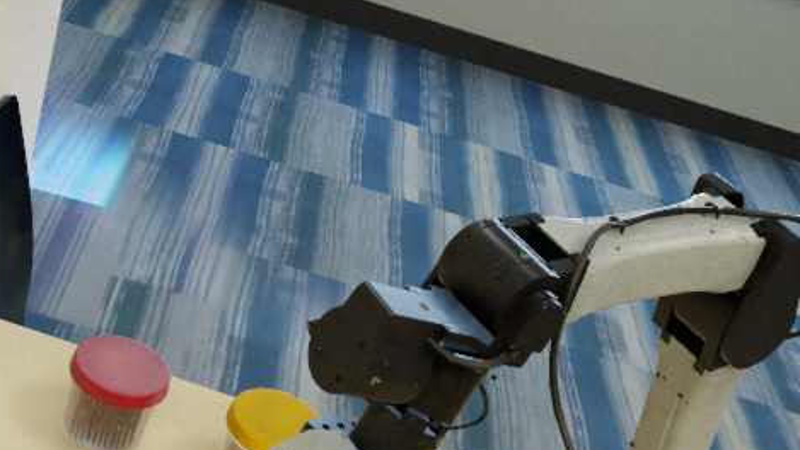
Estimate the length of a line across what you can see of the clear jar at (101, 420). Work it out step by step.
True span: about 7.8 cm
Opposite edges: (63, 407), (142, 436)
Apparent span = sqrt((142 - 63)^2 + (436 - 407)^2) = 84 px
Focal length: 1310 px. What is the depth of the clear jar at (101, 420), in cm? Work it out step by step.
Distance from the camera = focal length * true span / apparent span = 1310 * 7.8 / 84 = 121.6 cm
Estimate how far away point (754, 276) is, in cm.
95.0
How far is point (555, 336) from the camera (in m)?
0.85
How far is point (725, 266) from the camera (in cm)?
93.0
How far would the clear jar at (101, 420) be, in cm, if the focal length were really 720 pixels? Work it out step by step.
Distance from the camera = focal length * true span / apparent span = 720 * 7.8 / 84 = 66.9 cm
